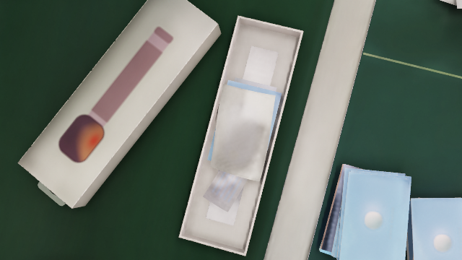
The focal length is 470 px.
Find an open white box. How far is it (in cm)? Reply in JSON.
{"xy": [258, 46], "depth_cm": 49.2}
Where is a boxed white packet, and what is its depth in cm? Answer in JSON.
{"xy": [247, 136], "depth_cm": 46.9}
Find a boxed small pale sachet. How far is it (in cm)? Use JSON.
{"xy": [230, 184], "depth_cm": 47.4}
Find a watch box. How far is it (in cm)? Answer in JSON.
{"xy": [170, 57], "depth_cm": 47.3}
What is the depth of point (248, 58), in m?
0.489
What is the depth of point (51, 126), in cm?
47.6
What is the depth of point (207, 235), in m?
0.479
